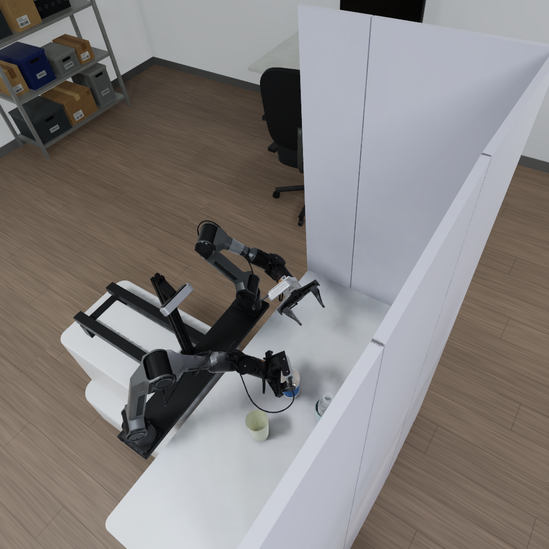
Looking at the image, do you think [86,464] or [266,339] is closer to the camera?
[266,339]

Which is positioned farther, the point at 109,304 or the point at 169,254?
the point at 169,254

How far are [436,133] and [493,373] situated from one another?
1665mm

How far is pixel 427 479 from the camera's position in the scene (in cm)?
208.5

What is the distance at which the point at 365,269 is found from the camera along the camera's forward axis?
68.81 inches

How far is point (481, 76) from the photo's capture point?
40.81 inches

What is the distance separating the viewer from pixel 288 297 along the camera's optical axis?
1497mm

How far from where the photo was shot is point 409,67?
111.8 cm

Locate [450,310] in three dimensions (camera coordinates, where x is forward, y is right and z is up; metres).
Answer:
(1.230, 0.477, -0.098)

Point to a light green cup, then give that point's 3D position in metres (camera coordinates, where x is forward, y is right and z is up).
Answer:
(253,423), at (1.507, -0.069, -0.496)

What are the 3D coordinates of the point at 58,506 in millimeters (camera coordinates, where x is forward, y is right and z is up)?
(2134, -1018, -1096)

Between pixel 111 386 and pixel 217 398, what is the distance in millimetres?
598

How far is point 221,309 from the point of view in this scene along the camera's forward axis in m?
2.807

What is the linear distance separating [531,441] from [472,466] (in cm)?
32.3

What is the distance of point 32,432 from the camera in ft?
7.818

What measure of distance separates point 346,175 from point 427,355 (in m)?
0.626

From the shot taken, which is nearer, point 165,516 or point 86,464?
point 165,516

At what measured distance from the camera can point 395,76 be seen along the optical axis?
3.787ft
